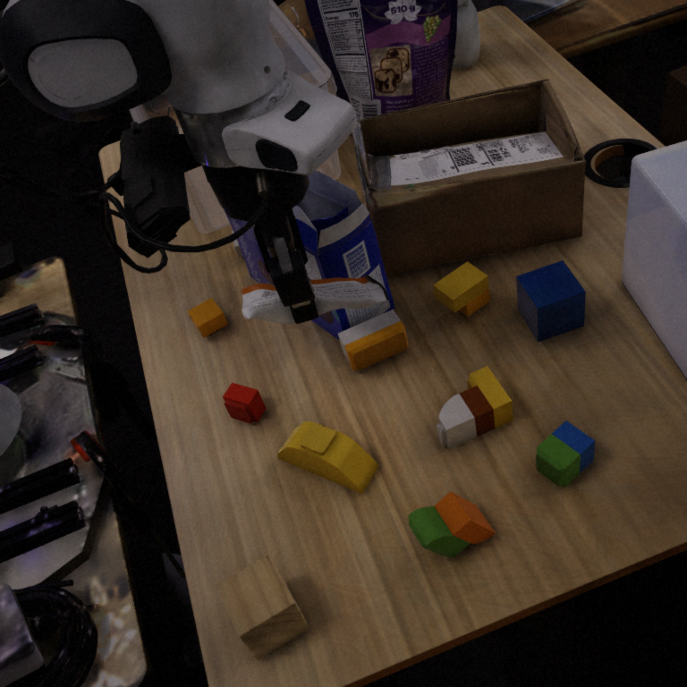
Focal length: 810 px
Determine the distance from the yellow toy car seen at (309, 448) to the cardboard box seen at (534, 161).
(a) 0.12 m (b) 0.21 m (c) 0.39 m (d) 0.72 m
(c) 0.39 m
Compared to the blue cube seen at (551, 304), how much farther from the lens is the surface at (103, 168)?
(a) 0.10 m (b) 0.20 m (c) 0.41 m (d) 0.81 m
(c) 0.41 m
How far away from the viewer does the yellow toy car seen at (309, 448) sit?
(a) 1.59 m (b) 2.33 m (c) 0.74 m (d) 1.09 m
(c) 0.74 m
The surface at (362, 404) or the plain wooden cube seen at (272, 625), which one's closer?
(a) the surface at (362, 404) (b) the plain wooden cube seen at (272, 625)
(b) the plain wooden cube seen at (272, 625)
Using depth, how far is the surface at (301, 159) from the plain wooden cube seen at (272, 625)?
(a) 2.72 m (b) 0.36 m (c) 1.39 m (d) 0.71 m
(b) 0.36 m
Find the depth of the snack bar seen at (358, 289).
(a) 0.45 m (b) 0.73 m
(b) 0.73 m
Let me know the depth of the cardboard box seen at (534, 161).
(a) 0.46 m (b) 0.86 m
(b) 0.86 m
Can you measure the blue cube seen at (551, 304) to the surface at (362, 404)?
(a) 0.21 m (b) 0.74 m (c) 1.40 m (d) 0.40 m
(a) 0.21 m
